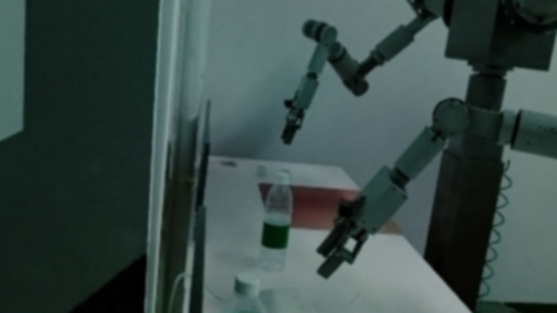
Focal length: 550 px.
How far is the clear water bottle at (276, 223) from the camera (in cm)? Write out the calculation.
True span ≈ 19.9 cm
Edge pixels: (270, 272), (281, 184)
Apparent span = √((281 − 270)² + (272 − 184)²) = 89 px
Depth = focal length × true span ÷ apparent span = 550 × 19.9 ÷ 89 = 123.0 cm
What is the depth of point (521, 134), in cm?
90.5
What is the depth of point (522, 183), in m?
2.73
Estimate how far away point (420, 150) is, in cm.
92.5
